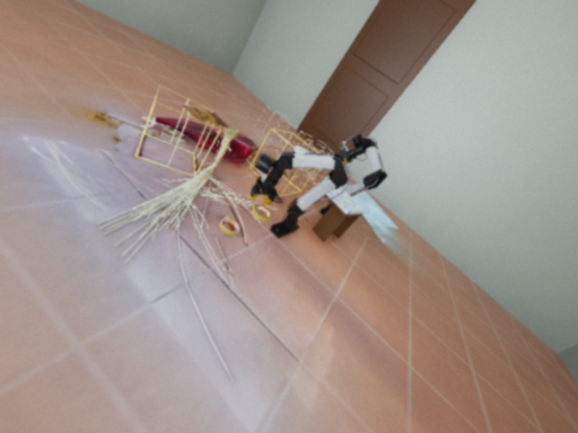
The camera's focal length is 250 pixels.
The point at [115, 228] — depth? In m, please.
Roughly 0.74 m.
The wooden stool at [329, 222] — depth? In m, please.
Roughly 1.42 m.
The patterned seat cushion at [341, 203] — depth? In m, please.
Roughly 1.35 m.
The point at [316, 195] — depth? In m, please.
Roughly 1.16 m.
